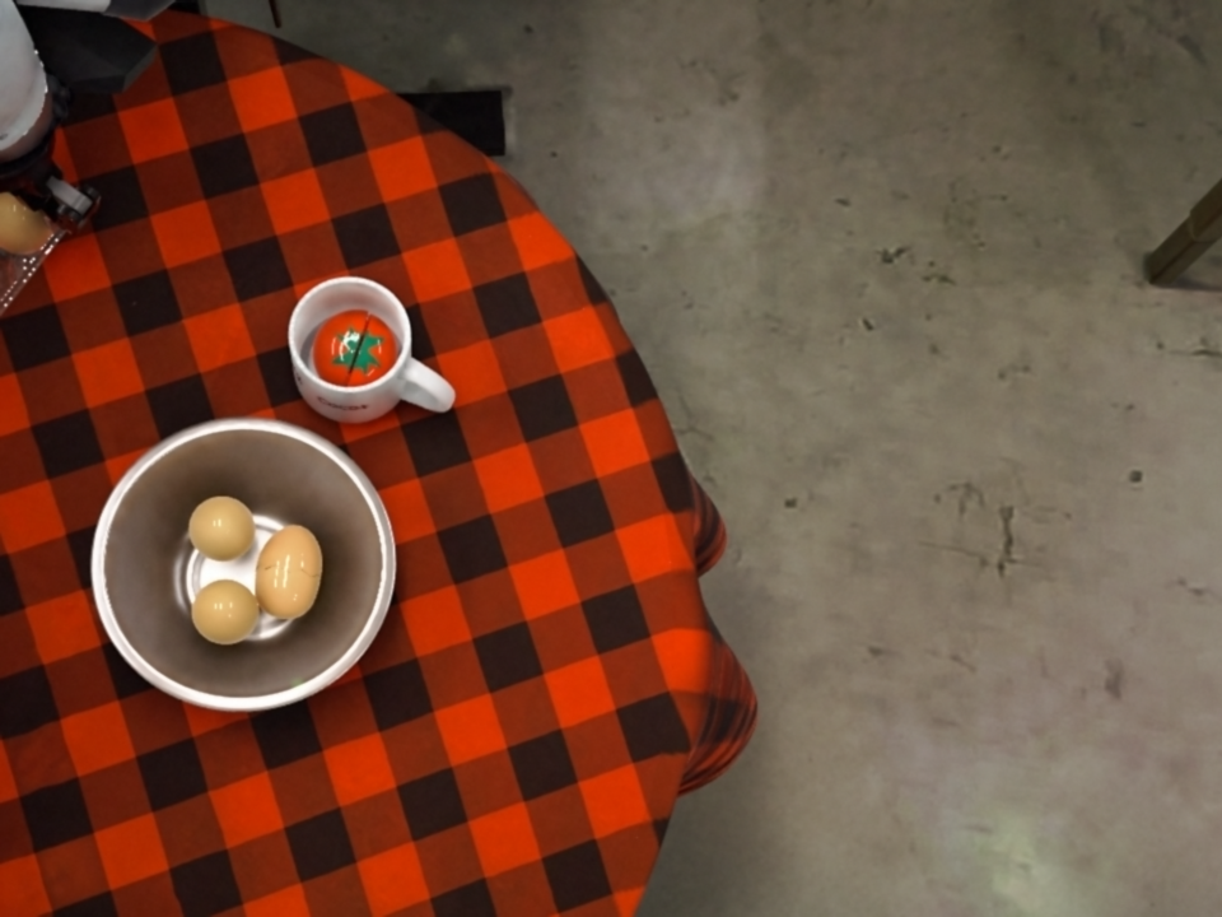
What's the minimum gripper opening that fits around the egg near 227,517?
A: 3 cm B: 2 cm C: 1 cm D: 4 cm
D
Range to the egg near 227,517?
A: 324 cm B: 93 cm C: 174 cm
C
